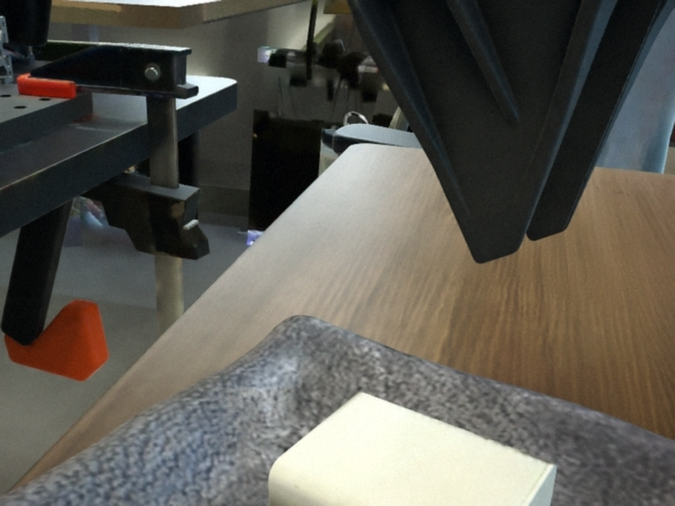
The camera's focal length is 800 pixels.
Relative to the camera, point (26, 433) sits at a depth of 144.8 cm.
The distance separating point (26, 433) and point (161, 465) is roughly 138.9 cm.
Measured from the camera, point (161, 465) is 19.2 cm away.
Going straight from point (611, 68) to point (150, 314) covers 179.4 cm.
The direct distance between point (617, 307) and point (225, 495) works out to 22.7 cm.
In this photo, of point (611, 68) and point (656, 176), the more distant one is point (656, 176).
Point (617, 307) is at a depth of 35.7 cm.
